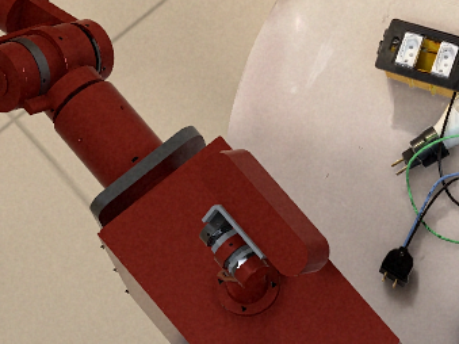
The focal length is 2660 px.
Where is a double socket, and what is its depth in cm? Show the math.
Location: (414, 61)
Edge pixels: (418, 86), (435, 28)
Size in pixels = √((435 − 418)² + (86 − 28)²) = 60 px
Actual size ≈ 7.7 cm
Depth = focal length × actual size / size in pixels = 2660 × 7.7 / 60 = 341.4 cm
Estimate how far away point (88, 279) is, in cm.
406.1
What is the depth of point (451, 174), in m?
3.235
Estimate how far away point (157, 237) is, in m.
2.801
